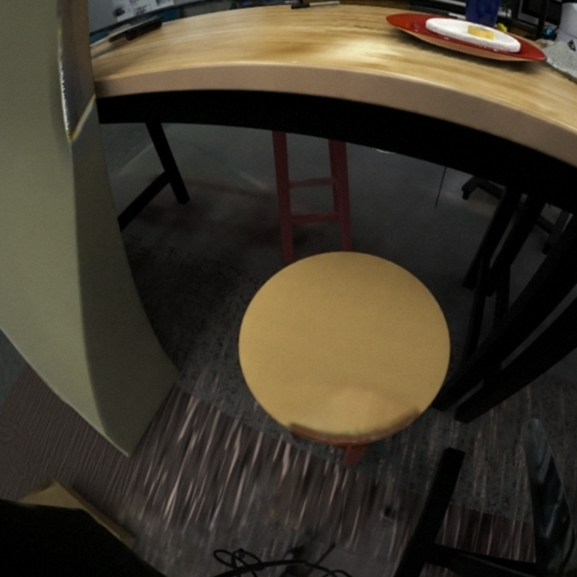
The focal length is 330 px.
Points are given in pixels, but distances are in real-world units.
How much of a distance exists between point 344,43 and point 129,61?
1.381 feet

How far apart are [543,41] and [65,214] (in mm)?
1099

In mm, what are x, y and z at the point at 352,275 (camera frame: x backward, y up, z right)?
(-540, 22, 106)

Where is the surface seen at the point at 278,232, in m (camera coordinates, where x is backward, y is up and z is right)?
(-1.466, 0.249, -0.044)

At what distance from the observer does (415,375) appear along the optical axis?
43.1 centimetres

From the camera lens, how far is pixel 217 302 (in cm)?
128.5

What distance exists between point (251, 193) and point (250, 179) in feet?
0.41

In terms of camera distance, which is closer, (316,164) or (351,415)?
(351,415)

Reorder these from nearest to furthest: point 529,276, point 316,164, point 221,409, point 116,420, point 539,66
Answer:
1. point 539,66
2. point 116,420
3. point 221,409
4. point 529,276
5. point 316,164

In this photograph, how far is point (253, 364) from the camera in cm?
47.0

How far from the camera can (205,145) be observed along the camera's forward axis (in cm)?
202.7

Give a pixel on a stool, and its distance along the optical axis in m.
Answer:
(281, 166), 0.998 m

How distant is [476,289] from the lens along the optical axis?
0.96 metres

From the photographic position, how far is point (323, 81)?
32.3cm

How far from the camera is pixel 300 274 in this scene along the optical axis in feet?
1.81

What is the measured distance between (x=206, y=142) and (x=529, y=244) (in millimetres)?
2020

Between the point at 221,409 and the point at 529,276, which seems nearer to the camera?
the point at 221,409

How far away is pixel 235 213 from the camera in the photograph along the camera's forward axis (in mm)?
1575
